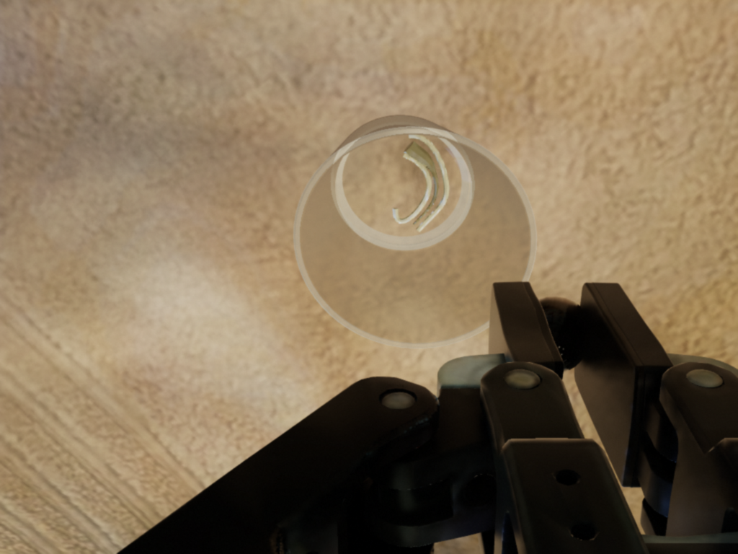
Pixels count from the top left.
<question>So how far is pixel 266,249 from the clear cup at 427,252?
1) 5 cm 2) 11 cm 3) 7 cm 4) 3 cm</question>
<answer>1) 5 cm</answer>
<question>From the camera's point of view, is pixel 41,264 or pixel 573,444 farther away?
1) pixel 573,444 2) pixel 41,264</question>
<answer>2) pixel 41,264</answer>
<question>How far into the scene is the clear cup at 427,252, counting from the camera?
1) 16 cm 2) 23 cm 3) 35 cm</question>
<answer>2) 23 cm</answer>
<question>Pixel 344,373 or pixel 482,13, which one's closer?
1) pixel 344,373 2) pixel 482,13</question>
<answer>2) pixel 482,13</answer>
